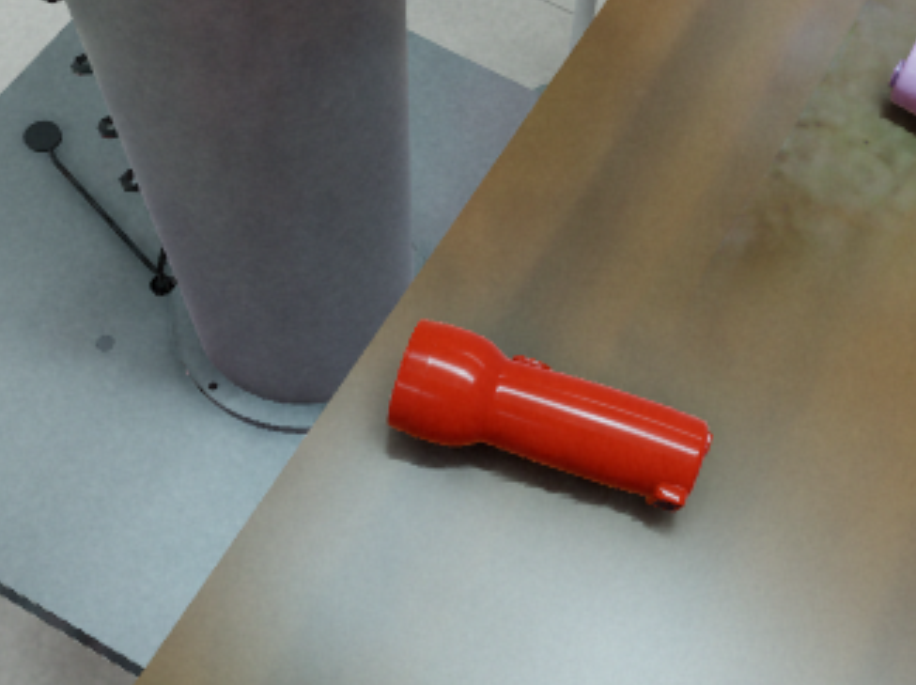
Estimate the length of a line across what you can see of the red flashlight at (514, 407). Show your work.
True span ≈ 11.6 cm
Edge pixels: (399, 369), (698, 469)
Span in pixels = √((698 - 399)² + (469 - 369)²) = 315 px
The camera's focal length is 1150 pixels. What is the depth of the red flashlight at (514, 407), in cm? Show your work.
Distance from the camera = focal length · true span / span in pixels = 1150 · 11.6 / 315 = 42.3 cm
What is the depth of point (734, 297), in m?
0.494
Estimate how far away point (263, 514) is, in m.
0.441
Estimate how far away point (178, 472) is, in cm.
79.0
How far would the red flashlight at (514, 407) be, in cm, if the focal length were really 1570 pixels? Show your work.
Distance from the camera = focal length · true span / span in pixels = 1570 · 11.6 / 315 = 57.8 cm
